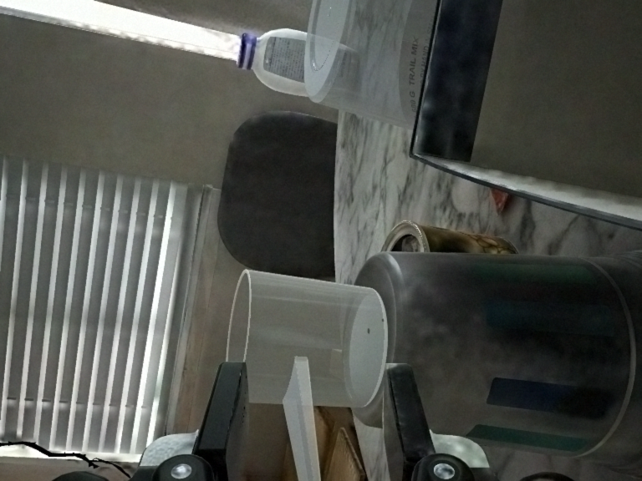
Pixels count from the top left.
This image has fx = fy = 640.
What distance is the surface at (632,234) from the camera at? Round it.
28 centimetres.
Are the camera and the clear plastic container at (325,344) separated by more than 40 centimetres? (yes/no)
No.
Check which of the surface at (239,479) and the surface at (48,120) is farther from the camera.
The surface at (48,120).
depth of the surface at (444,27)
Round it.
23 centimetres.
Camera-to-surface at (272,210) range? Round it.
170 centimetres.
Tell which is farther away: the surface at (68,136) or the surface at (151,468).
The surface at (68,136).
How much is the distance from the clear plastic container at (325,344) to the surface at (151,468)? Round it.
8 centimetres.
